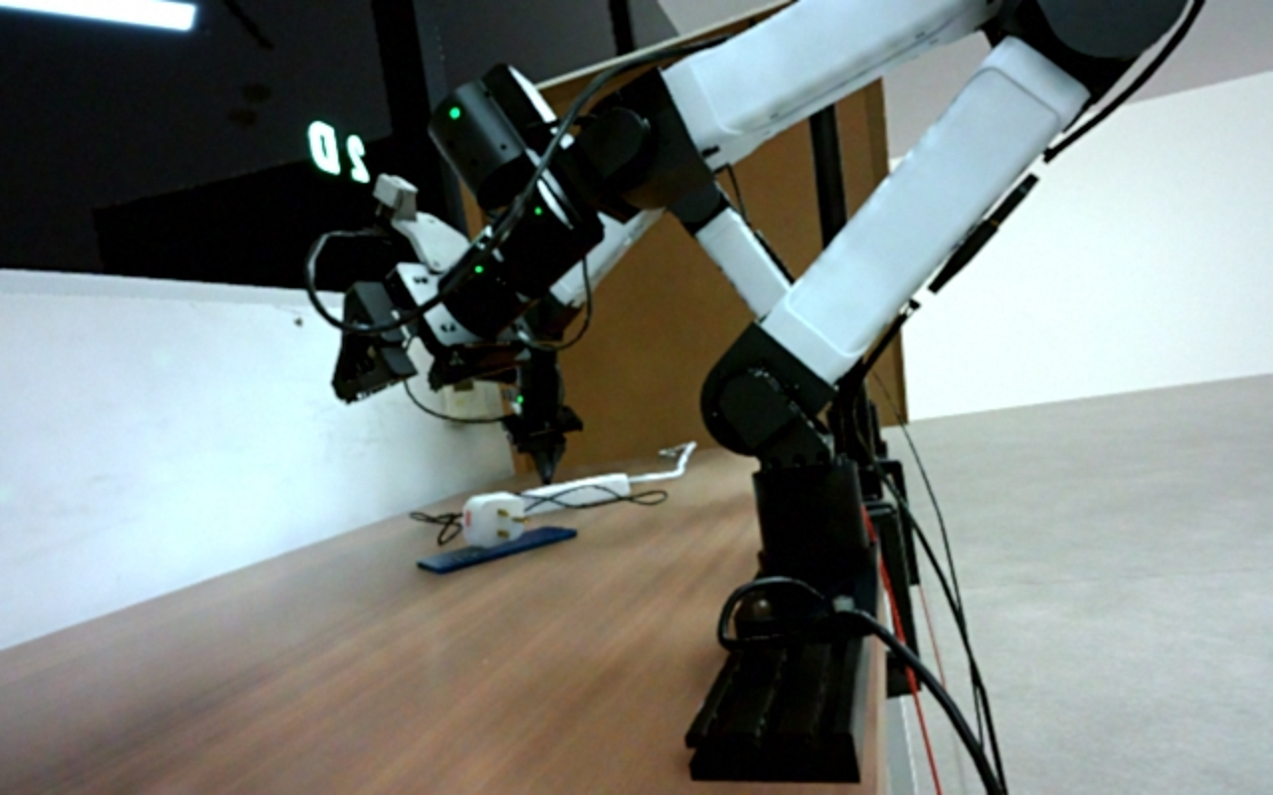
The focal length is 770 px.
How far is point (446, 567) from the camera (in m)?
0.742
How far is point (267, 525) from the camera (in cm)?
104.2
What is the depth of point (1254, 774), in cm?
141.4
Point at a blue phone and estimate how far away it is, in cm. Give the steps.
Location: (466, 559)
Edge pixels: (421, 569), (576, 528)
Span in pixels = sqrt((576 - 421)^2 + (569 - 528)^2) = 160 px
True span ≈ 16.6 cm
Depth = focal length * true span / span in pixels = 770 * 16.6 / 160 = 79.9 cm
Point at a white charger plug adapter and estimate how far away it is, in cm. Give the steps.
Location: (494, 521)
Edge pixels: (463, 524), (522, 517)
Span in pixels = sqrt((522 - 463)^2 + (524 - 517)^2) = 59 px
True span ≈ 6.3 cm
Depth = focal length * true span / span in pixels = 770 * 6.3 / 59 = 82.2 cm
